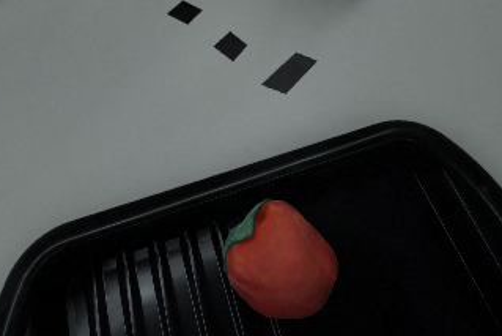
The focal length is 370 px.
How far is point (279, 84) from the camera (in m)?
0.254
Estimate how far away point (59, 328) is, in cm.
18.4
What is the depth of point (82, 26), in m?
0.278
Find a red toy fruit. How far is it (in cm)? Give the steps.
Pixel: (263, 245)
Edges: (240, 224), (322, 306)
Size in the image = sqrt((322 - 240)^2 + (306 - 224)^2) = 116 px
Actual size ≈ 5.3 cm
Depth = focal length * actual size / size in the image = 370 * 5.3 / 116 = 16.9 cm
